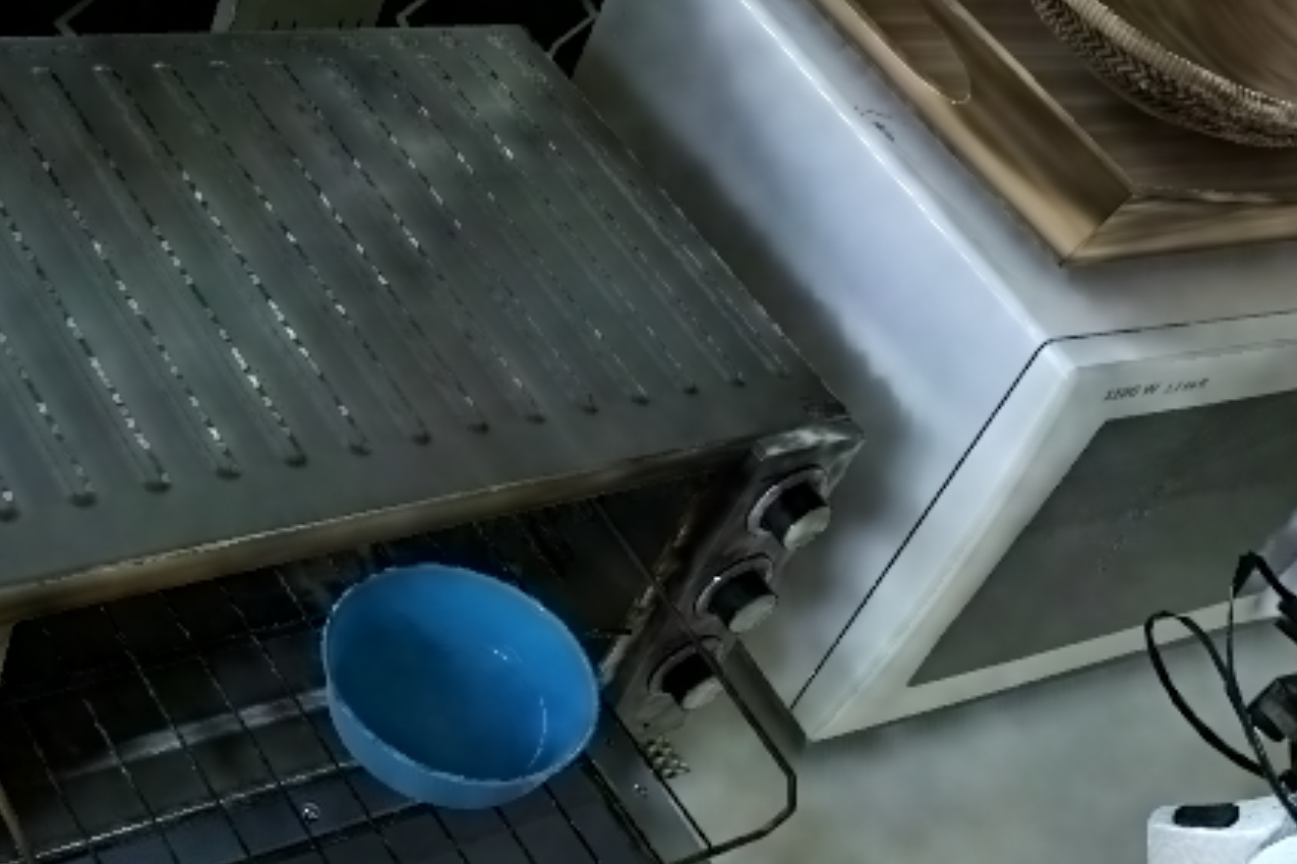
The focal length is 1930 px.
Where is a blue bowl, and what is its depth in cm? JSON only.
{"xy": [474, 648], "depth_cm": 83.6}
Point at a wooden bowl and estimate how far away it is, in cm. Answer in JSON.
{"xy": [1243, 25], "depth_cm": 117.4}
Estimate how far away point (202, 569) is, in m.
0.69
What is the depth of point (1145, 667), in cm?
126.9
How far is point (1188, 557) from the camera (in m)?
1.13
